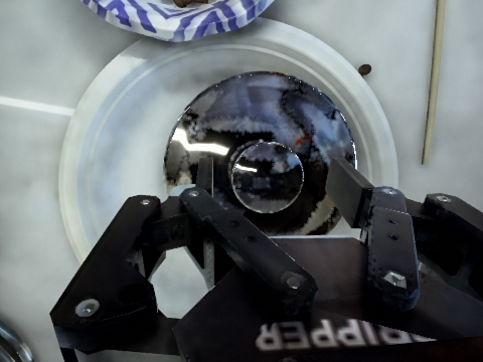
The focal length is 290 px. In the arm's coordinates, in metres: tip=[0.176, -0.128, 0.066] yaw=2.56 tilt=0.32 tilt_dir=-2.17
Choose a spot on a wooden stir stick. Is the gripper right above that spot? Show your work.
Wooden stir stick: at (436, 69)
Spot straight below the gripper: (262, 165)
Gap right in the picture ≈ 0.124 m
Gap up in the picture ≈ 0.065 m
Picture right, in the arm's axes = (cos(yaw), sin(yaw)) = (cos(2.56), sin(2.56)) = (-0.836, 0.549)
Picture up, in the arm's axes = (-sin(yaw), cos(yaw)) = (-0.549, -0.836)
Move = gap right · picture right + gap up · picture up = 0.124 · (-0.836, 0.549) + 0.065 · (-0.549, -0.836) = (-0.139, 0.014) m
New position = tip + move = (0.176, -0.128) + (-0.139, 0.014) = (0.037, -0.114) m
Length of the move = √((-0.139)² + 0.014²) = 0.140 m
Lined up (within 0.02 m)? 0.140 ≥ 0.02, so no
